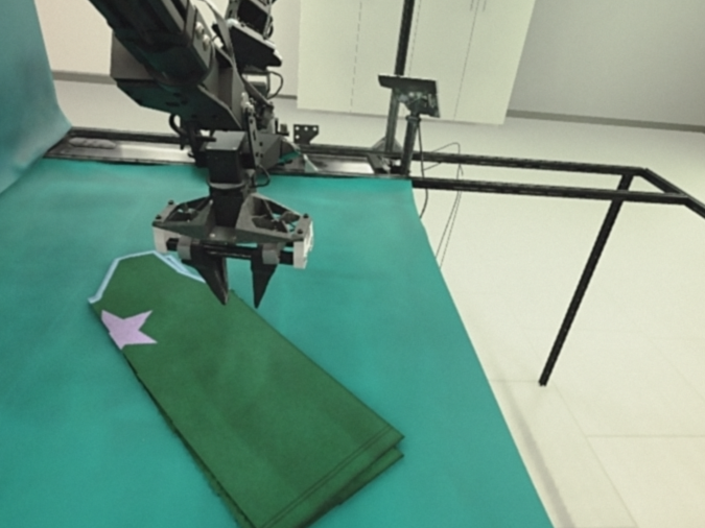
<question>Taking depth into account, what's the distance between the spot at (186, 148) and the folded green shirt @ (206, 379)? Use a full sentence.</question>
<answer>The actual distance between the spot at (186, 148) and the folded green shirt @ (206, 379) is close to 0.734 m.</answer>
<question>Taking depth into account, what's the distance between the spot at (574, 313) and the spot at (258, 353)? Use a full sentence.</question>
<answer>The actual distance between the spot at (574, 313) and the spot at (258, 353) is close to 1.195 m.</answer>
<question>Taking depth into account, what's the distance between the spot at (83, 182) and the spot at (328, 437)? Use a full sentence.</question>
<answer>The actual distance between the spot at (83, 182) and the spot at (328, 437) is close to 0.710 m.</answer>
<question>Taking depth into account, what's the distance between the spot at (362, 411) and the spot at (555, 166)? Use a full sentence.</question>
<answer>The actual distance between the spot at (362, 411) and the spot at (555, 166) is close to 0.956 m.</answer>
